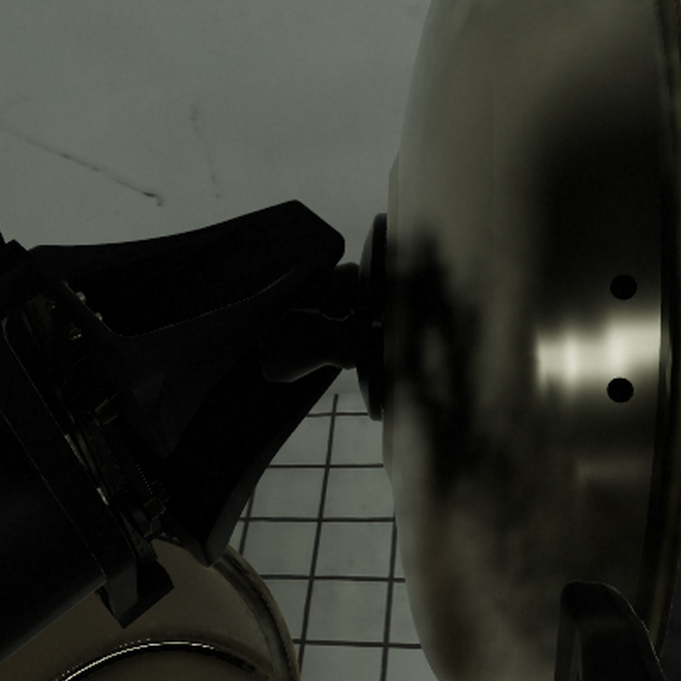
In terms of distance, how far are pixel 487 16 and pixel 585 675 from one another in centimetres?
11.7

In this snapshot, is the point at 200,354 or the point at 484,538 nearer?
the point at 484,538

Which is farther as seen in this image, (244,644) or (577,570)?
(244,644)

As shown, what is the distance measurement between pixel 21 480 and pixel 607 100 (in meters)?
0.13

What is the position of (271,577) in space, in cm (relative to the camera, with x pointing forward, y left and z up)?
(55.2, 4.2, -14.2)

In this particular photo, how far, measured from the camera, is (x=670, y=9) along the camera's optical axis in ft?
0.48

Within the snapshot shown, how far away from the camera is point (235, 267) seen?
0.22 meters

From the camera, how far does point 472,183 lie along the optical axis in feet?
0.51

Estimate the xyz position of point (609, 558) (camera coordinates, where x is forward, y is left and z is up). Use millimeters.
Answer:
(147, -42, -34)

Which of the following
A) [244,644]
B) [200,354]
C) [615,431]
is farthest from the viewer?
[244,644]

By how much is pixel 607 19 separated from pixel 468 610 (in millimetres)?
105

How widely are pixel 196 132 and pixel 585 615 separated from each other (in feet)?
1.33

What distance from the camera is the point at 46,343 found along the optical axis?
0.608 feet

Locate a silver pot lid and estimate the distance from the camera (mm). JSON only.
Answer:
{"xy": [566, 186], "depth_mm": 143}

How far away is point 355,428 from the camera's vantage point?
61.2 centimetres

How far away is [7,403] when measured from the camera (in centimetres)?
17.1

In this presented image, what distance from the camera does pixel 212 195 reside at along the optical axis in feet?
1.66

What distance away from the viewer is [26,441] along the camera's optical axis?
176 mm
